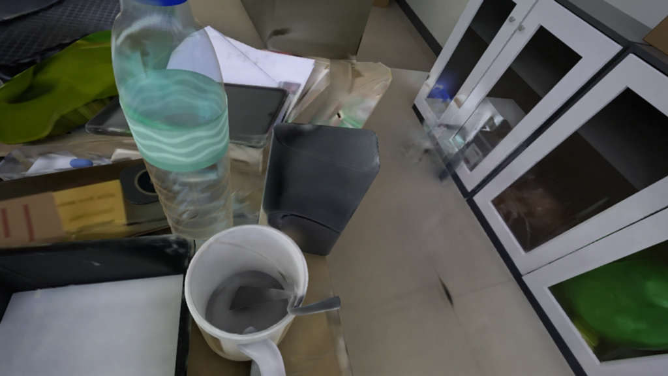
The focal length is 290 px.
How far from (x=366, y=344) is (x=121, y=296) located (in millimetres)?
964

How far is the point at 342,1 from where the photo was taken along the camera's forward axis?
1.661ft

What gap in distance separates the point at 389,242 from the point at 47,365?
1.208 metres

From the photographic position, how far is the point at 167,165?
0.167 m

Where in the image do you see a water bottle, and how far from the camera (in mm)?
(190, 84), 136 mm

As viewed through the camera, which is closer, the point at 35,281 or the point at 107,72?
the point at 35,281

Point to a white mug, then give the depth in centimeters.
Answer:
(249, 323), 26.3 centimeters

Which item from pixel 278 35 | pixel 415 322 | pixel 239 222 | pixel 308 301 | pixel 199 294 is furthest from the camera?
pixel 415 322

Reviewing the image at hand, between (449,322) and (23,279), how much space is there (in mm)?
1266

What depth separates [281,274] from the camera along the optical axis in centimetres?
27.1

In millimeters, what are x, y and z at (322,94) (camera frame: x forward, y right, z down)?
(454, -18, -147)

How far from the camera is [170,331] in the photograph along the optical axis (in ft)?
0.785

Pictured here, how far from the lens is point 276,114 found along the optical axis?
0.354m

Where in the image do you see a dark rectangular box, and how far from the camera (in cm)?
[308, 168], 21.5 cm

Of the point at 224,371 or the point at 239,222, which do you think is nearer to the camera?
the point at 224,371

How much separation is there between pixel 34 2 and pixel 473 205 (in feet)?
5.587

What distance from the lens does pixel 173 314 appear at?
24.7 cm

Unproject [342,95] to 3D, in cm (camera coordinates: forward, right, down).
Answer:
(52.7, 1.5, -17.0)

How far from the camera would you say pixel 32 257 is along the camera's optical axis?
21.4 cm

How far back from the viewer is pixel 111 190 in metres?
0.279
